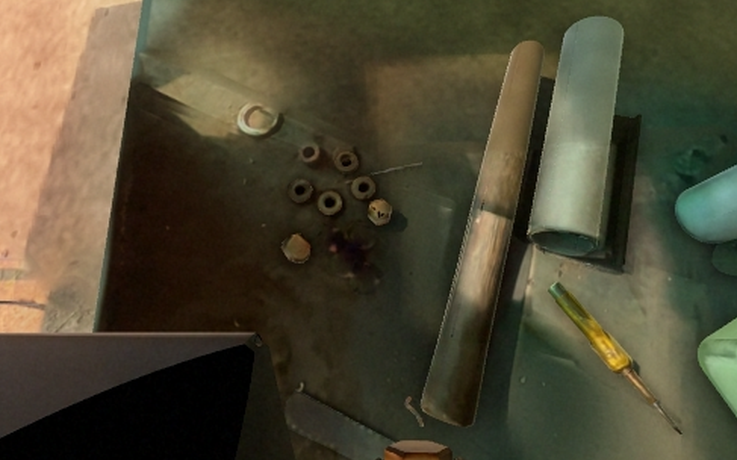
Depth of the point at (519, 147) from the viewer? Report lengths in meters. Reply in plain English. The point at (519, 147) is at a depth of 0.273 meters.
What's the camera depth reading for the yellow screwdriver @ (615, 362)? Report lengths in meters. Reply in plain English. The yellow screwdriver @ (615, 362) appears at a camera distance of 0.246 meters.
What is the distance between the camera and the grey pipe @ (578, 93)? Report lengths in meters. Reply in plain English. The depth of the grey pipe @ (578, 93) is 0.267 meters.
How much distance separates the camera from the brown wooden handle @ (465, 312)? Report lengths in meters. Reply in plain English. The distance between the lens and the brown wooden handle @ (465, 312) is 0.245 meters.
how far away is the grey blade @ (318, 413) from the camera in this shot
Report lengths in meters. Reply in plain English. The grey blade @ (318, 413) appears at a camera distance of 0.268 meters.
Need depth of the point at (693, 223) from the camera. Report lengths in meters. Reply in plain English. The point at (693, 223) lies at roughly 0.266 meters from the camera.
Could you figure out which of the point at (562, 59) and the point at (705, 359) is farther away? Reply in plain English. Measured from the camera, the farther of the point at (562, 59) and the point at (705, 359) is the point at (562, 59).
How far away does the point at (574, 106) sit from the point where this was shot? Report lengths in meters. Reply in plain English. In camera coordinates, the point at (574, 106) has a depth of 0.265 meters.
